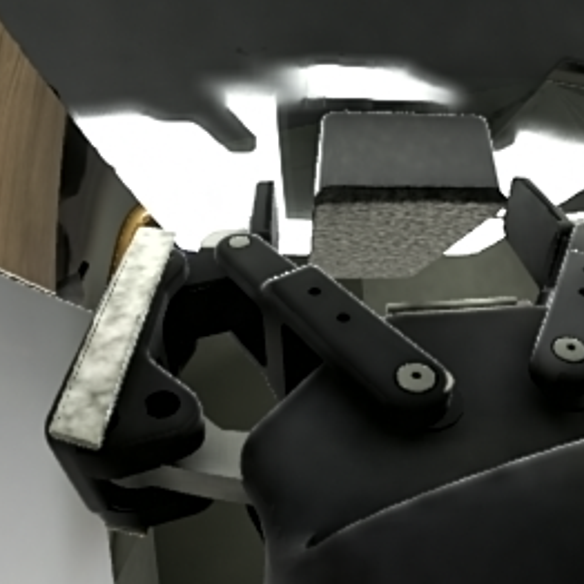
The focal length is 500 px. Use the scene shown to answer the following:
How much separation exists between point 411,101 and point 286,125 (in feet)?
0.126

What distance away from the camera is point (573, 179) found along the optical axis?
184 millimetres

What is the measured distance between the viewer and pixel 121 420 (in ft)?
0.241

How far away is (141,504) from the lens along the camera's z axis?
81mm

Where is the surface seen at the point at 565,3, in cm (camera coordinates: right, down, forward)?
(5.6, -5.6, 7.9)

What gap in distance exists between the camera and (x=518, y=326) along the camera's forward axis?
3.63 inches

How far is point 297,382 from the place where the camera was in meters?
0.110

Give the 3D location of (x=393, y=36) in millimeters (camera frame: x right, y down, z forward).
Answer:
(22, -54, 96)

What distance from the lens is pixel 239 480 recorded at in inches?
2.96

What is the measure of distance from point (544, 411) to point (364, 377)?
0.031m

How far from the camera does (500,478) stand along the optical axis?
4.2 centimetres

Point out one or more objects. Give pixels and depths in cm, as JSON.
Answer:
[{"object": "rectangular block", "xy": [384, 179], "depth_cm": 12.6}]

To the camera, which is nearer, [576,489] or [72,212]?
[576,489]

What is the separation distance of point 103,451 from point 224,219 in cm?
19.3

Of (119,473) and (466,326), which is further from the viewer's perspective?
(466,326)

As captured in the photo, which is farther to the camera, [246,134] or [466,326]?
[246,134]

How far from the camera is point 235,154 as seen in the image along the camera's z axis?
166 mm

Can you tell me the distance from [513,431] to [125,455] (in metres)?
0.059
